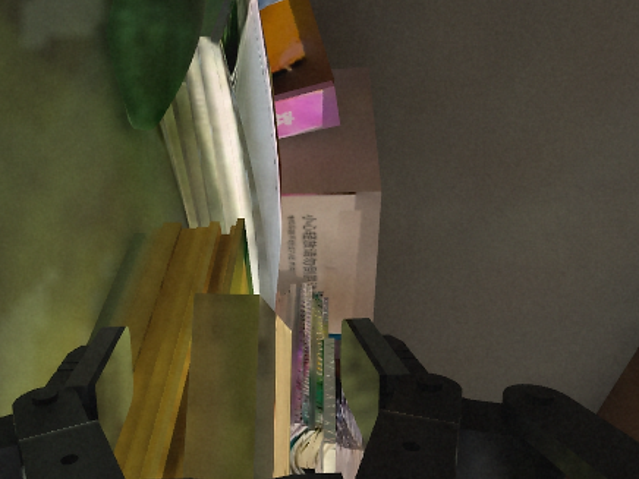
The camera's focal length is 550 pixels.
**Question:** what's the real distance the surface at column 349, row 57 to the surface at column 608, row 139
(Unit: m) Tell me briefly.
**Answer:** 0.7 metres or so.

**Question:** what's the real distance the surface at column 504, row 286 to the surface at column 110, row 30
(Unit: m) Tell me briefly.
**Answer:** 1.8 metres or so.

**Question:** what's the real distance the surface at column 548, row 472 to the surface at column 441, row 76
(Unit: m) Tell me briefly.
**Answer:** 1.4 metres or so.

**Question:** please estimate depth for the surface at column 608, row 139
(Unit: m) Tell me briefly.
**Answer:** It's roughly 1.5 metres from the lens.

**Question:** Is the surface at column 110, row 30 less than 0.5 metres away from where the picture was taken? Return a boolean.
**Answer:** true

**Question:** I wonder if the surface at column 441, row 76 is further away from the camera than the surface at column 504, row 286. Return a boolean.
**Answer:** false

**Question:** For my depth test, please say which of the surface at column 490, row 98 and the surface at column 548, row 472 is the farther object. Tell me briefly.
**Answer:** That's the surface at column 490, row 98.

**Question:** How far off is the surface at column 349, row 57 from whoever took this picture, in m? Tell me briefly.
**Answer:** The depth is 1.4 metres.

